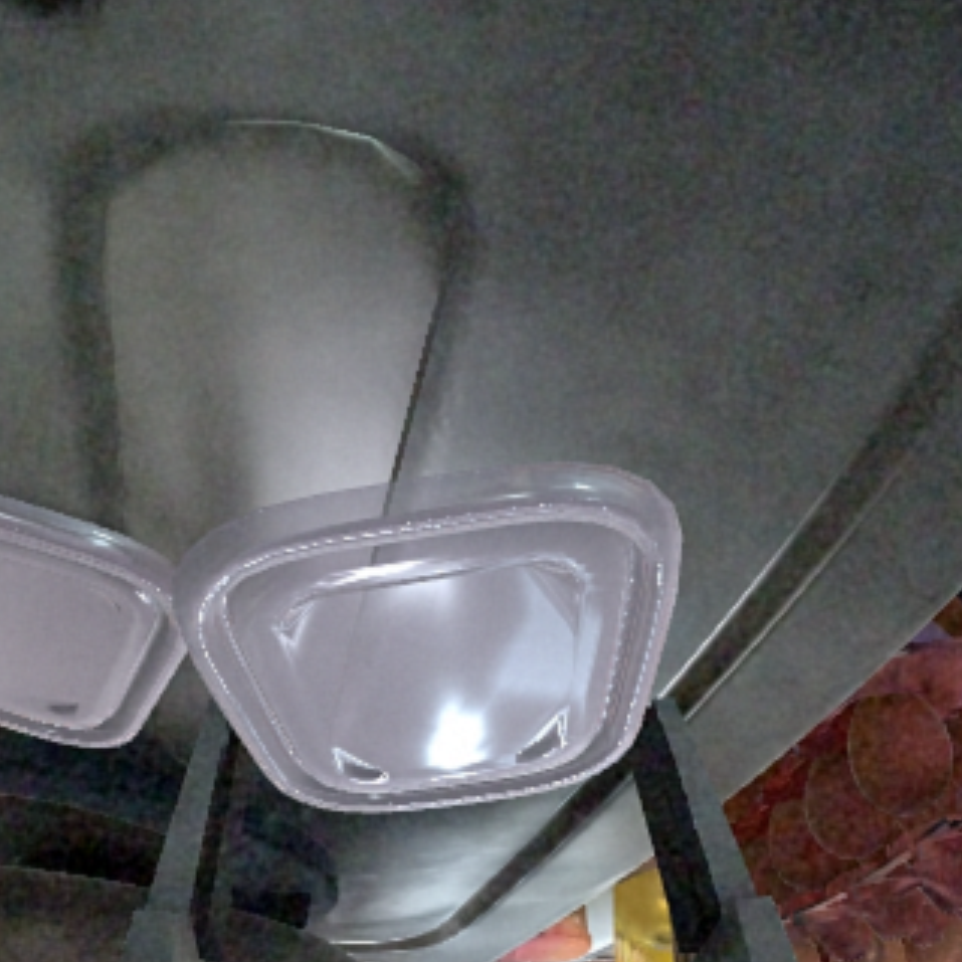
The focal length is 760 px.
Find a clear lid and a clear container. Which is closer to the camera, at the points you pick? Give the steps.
Clear lid: at (22, 598), depth ≈ 13.7 cm
Clear container: at (318, 610), depth ≈ 10.3 cm
Compare the depths: 10.3 < 13.7
Answer: clear container
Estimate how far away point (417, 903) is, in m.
0.309
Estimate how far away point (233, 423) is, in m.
0.106
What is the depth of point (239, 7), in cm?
6.1
